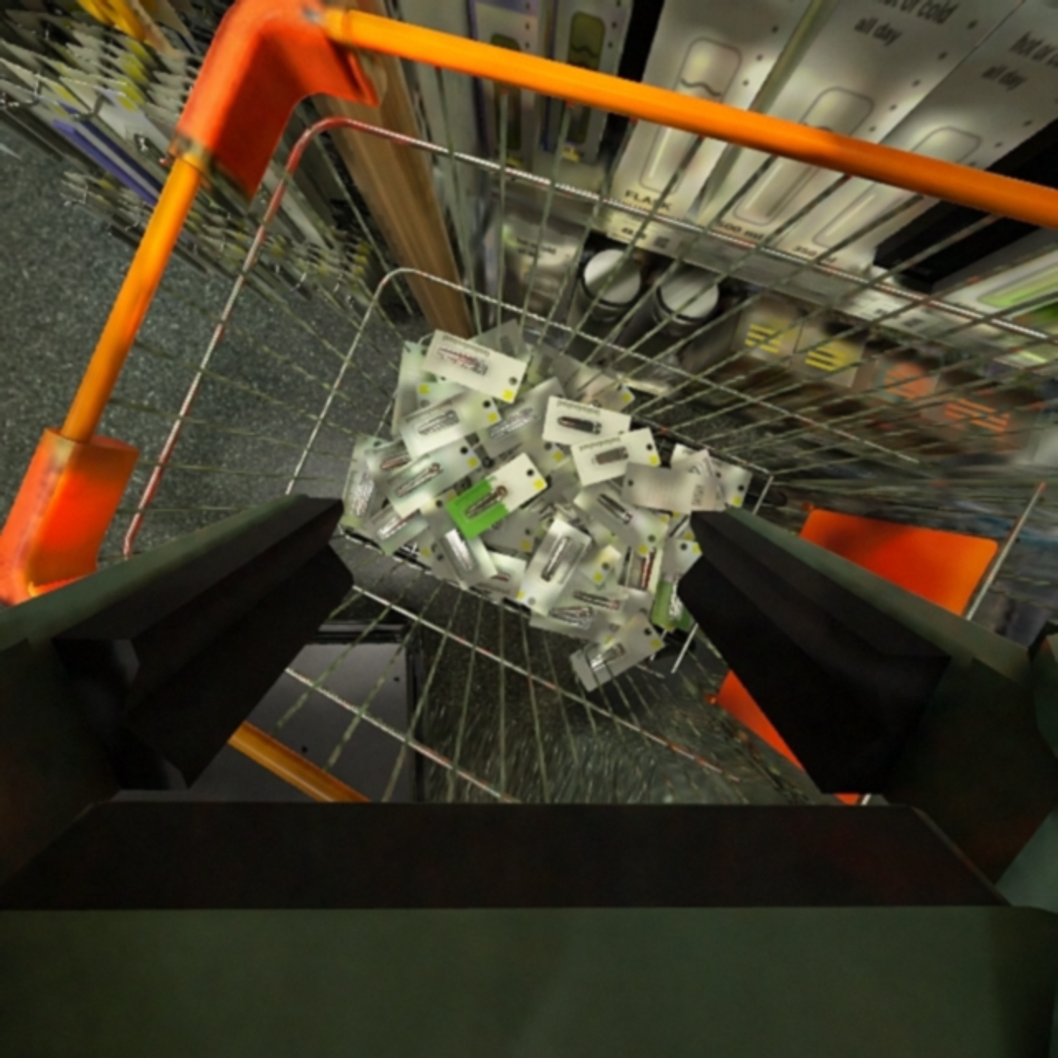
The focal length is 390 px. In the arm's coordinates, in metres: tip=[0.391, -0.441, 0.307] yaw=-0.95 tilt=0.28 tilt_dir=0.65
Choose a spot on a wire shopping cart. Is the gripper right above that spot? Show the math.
Wire shopping cart: at (242, 121)
Spot straight below the gripper: (519, 503)
Offset right in the picture ≈ -0.156 m
Offset up in the picture ≈ 0.206 m
Picture right, in the arm's axes = (cos(yaw), sin(yaw)) = (cos(-0.95), sin(-0.95)) = (0.582, -0.813)
Picture up, in the arm's axes = (-sin(yaw), cos(yaw)) = (0.813, 0.582)
Move = offset right × picture right + offset up × picture up = -0.156 × (0.582, -0.813) + 0.206 × (0.813, 0.582) = (0.077, 0.247) m
New position = tip + move = (0.391, -0.441) + (0.077, 0.247) = (0.468, -0.194) m
Distance to move = √(0.077² + 0.247²) = 0.259 m
Lined up (within 0.02 m)? 0.259 ≥ 0.02, so no
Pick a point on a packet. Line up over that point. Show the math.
Packet: at (513, 569)
Spot straight below the gripper: (519, 503)
Offset right in the picture ≈ -0.005 m
Offset up in the picture ≈ -0.085 m
Picture right, in the arm's axes = (cos(yaw), sin(yaw)) = (cos(-0.95), sin(-0.95)) = (0.582, -0.813)
Picture up, in the arm's axes = (-sin(yaw), cos(yaw)) = (0.813, 0.582)
Move = offset right × picture right + offset up × picture up = -0.005 × (0.582, -0.813) + (-0.085) × (0.813, 0.582) = (-0.072, -0.045) m
New position = tip + move = (0.391, -0.441) + (-0.072, -0.045) = (0.319, -0.486) m
Distance to move = √((-0.072)² + (-0.045)²) = 0.085 m
Lined up before moving (within 0.02 m)? 0.085 ≥ 0.02, so no
